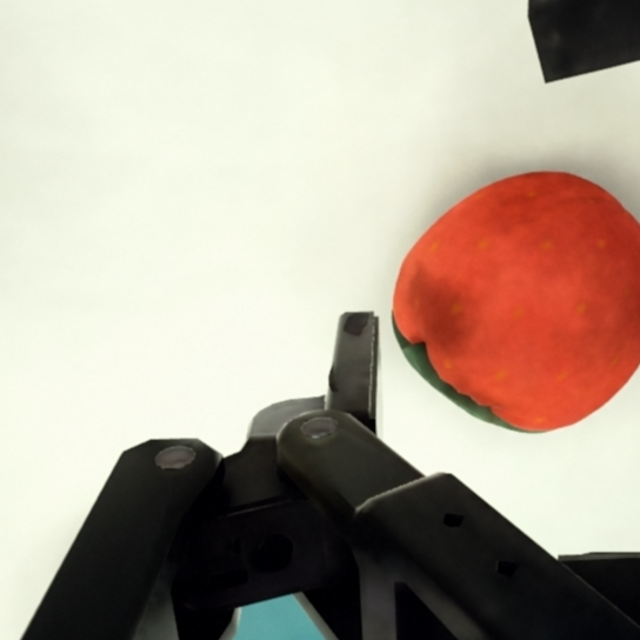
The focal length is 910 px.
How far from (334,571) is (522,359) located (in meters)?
0.064

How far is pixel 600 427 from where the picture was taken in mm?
230

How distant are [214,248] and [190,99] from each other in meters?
0.035

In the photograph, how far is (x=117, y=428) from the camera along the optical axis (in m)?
0.237

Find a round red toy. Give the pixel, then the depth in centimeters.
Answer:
(498, 319), 16.9 centimeters

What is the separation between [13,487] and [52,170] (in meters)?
0.089

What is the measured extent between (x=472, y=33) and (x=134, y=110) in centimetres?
7.6

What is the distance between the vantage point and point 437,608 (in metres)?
0.089

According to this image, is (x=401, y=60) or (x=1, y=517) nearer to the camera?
(x=401, y=60)

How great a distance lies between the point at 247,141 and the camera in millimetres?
204

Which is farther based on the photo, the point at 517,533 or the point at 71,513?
the point at 71,513

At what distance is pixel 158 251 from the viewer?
21.6cm

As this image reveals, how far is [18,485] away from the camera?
0.246 m

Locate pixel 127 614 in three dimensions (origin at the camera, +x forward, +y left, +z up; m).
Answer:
(0.091, 0.019, -0.029)

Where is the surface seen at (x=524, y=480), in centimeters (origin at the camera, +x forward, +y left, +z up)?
(23.8, -5.3, -4.2)

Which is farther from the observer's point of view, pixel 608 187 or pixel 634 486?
pixel 634 486

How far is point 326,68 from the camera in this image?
0.196 m

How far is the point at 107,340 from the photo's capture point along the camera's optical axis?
0.744 ft
